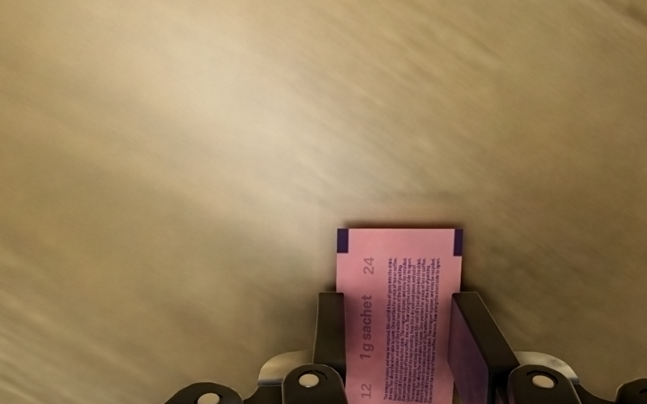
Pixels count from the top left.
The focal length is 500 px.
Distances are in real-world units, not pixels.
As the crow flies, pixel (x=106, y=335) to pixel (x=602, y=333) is 14.7 cm.
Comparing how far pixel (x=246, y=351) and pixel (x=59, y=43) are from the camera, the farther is pixel (x=246, y=351).
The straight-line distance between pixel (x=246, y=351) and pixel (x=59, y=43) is 9.9 cm.
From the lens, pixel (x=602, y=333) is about 14.8 cm away.
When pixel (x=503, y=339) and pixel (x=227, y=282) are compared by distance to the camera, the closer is pixel (x=503, y=339).
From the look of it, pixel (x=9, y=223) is 14.2 cm from the camera.
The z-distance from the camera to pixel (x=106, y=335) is 15.1 cm.
